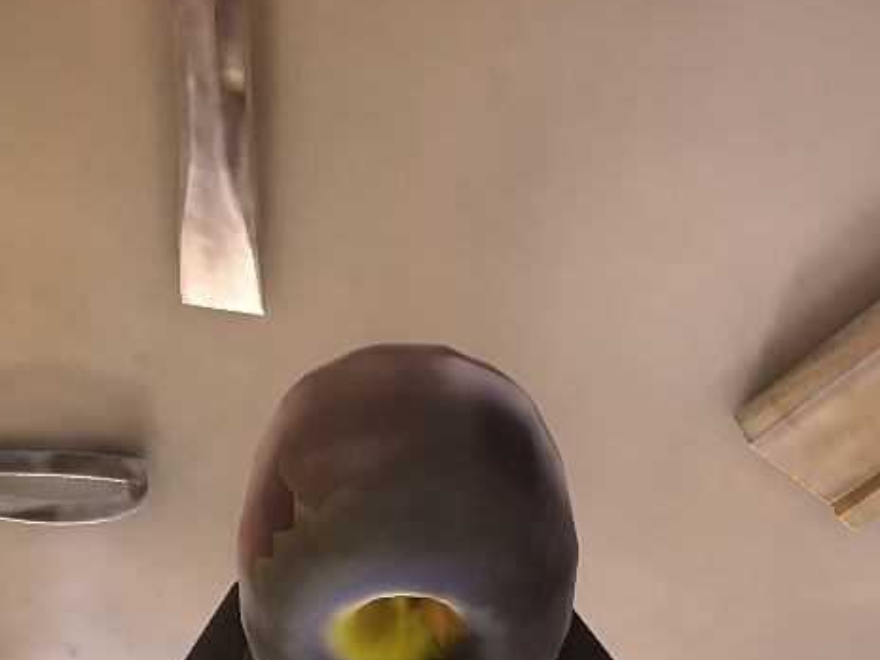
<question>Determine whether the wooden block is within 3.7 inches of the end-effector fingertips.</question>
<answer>no</answer>
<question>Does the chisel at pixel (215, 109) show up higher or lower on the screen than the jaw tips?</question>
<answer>higher</answer>
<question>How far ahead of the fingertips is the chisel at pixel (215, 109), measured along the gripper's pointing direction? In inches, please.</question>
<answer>approximately 4.3 inches</answer>
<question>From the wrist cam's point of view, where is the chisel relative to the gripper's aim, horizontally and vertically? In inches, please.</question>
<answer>1.5 inches to the left, then 1.2 inches up</answer>
